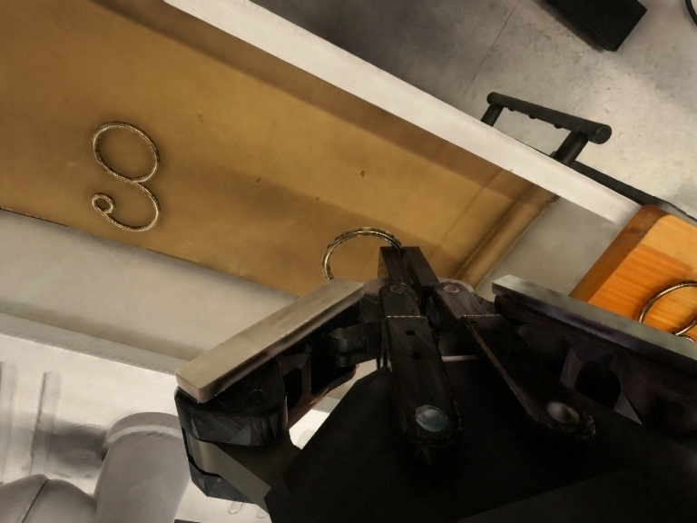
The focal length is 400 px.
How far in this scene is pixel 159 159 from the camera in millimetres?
228

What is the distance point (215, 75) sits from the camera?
0.21 metres

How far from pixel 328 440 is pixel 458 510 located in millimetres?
26

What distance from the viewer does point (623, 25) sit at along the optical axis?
2.116ft

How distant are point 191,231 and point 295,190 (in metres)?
0.07

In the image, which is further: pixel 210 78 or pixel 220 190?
pixel 220 190

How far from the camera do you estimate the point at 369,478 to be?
6.9 centimetres

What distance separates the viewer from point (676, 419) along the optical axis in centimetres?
8.6

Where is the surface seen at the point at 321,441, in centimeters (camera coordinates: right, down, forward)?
(-0.5, 3.4, 7.7)

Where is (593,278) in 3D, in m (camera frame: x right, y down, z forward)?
(0.119, 0.008, 0.194)

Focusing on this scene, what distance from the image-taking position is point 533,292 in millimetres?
119

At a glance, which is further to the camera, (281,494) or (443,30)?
(443,30)

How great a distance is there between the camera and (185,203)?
249mm

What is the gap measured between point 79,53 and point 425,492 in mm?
239

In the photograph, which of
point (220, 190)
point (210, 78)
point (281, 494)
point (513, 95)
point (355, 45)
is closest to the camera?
point (281, 494)

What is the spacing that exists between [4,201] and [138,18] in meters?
0.14

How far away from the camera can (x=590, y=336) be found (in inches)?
4.21
